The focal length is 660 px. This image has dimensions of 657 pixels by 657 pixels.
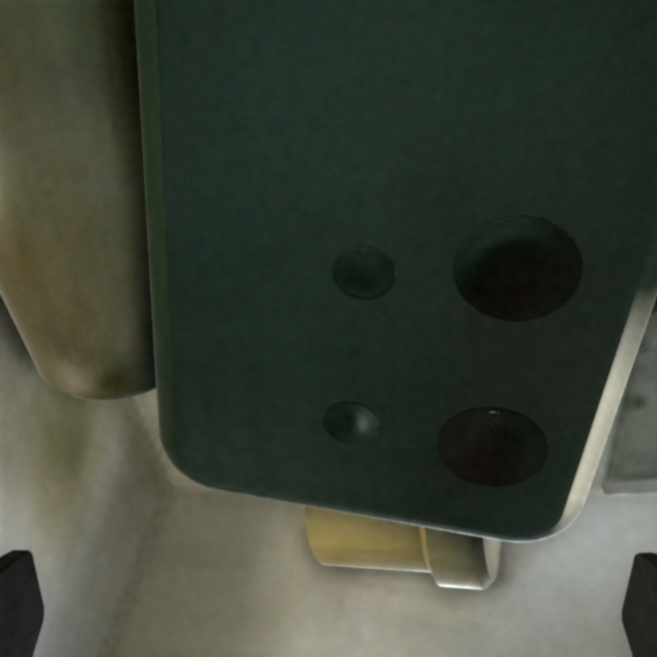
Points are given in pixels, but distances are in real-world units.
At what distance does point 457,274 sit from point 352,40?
3.7cm

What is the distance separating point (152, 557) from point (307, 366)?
106 mm

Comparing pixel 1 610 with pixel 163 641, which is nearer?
pixel 1 610

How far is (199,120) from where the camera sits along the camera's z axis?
0.325 feet

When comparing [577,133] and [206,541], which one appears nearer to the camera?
[577,133]

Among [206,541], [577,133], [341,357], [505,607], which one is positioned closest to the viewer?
[577,133]

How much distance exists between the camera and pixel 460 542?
146 millimetres

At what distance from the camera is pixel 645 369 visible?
0.463ft

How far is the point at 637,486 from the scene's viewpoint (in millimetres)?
161

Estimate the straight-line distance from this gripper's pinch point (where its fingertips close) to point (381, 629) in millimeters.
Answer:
64

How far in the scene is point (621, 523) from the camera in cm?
17.1

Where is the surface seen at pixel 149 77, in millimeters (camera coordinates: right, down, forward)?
(-26, -37, 98)

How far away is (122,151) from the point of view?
4.38 inches

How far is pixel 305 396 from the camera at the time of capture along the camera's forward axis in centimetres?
11.9

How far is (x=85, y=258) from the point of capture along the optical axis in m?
0.12

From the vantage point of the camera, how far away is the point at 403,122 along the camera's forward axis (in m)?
0.09

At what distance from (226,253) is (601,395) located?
0.215 feet

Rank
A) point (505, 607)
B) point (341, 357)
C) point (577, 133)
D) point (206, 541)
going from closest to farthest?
point (577, 133), point (341, 357), point (505, 607), point (206, 541)

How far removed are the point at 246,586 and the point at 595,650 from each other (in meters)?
0.09

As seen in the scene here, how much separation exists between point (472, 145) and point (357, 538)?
0.10m

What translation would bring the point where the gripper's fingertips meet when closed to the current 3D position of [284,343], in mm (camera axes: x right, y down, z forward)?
(-8, -38, 8)

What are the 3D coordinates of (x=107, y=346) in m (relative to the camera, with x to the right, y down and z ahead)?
(-0.042, 0.003, 0.127)

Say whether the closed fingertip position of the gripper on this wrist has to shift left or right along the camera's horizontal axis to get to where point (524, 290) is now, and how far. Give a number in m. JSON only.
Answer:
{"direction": "right", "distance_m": 0.029}

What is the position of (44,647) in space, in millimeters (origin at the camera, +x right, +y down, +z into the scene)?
(-63, 71, 148)

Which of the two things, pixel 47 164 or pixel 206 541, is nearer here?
pixel 47 164

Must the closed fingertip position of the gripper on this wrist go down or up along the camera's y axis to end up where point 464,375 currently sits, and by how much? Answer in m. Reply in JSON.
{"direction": "up", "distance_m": 0.033}

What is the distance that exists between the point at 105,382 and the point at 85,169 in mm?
44
